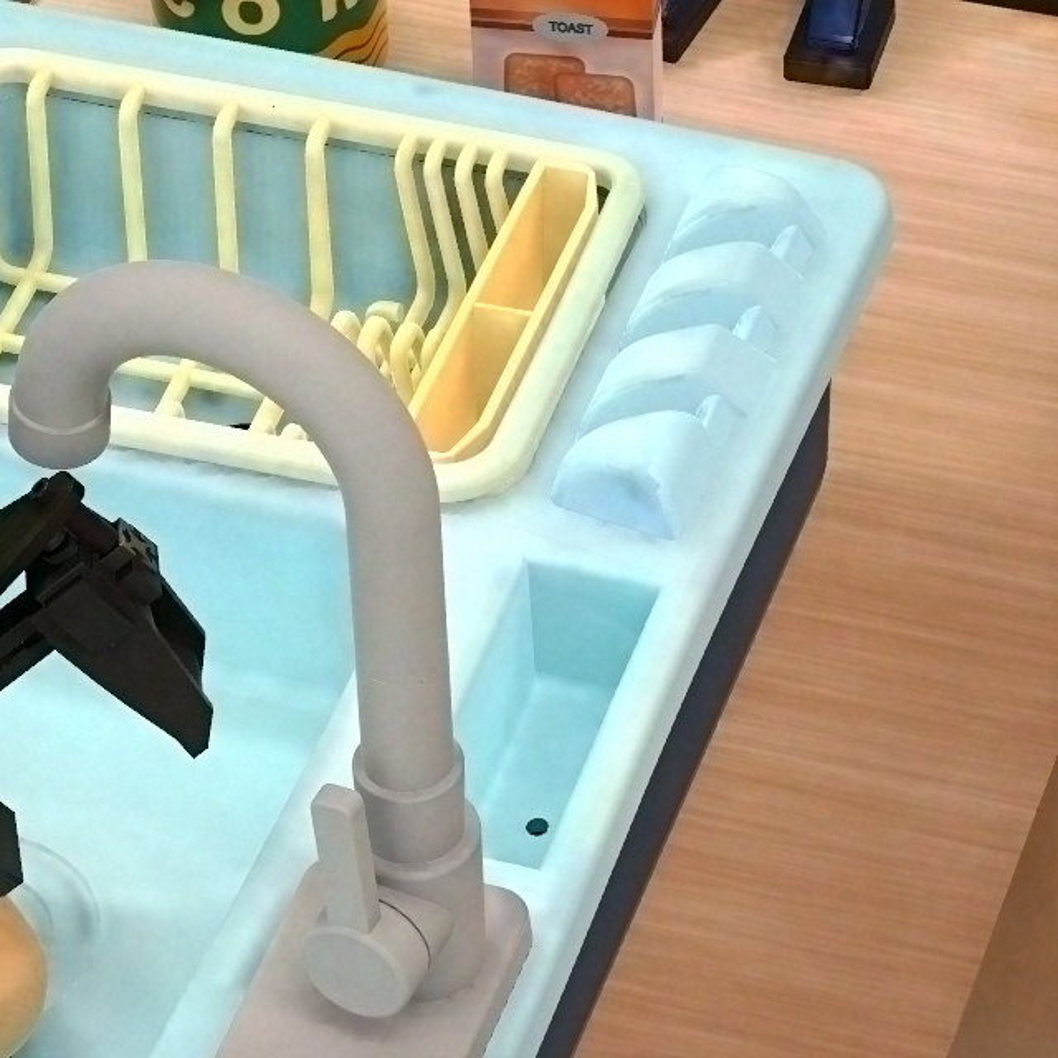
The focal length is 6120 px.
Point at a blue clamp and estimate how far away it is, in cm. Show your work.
Pixel: (815, 42)
Edges: (792, 35), (884, 46)
Size in pixels = √((884 - 792)² + (46 - 35)²) = 93 px
Physical size ≈ 2.5 cm
Distance = focal length × physical size / size in pixels = 6120 × 2.5 / 93 = 164.5 cm
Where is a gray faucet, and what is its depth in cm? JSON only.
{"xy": [384, 886], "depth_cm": 126.5}
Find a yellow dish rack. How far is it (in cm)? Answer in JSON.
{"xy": [514, 314], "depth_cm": 145.0}
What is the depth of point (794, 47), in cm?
164.6
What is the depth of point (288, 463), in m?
1.418
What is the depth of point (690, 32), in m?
1.658
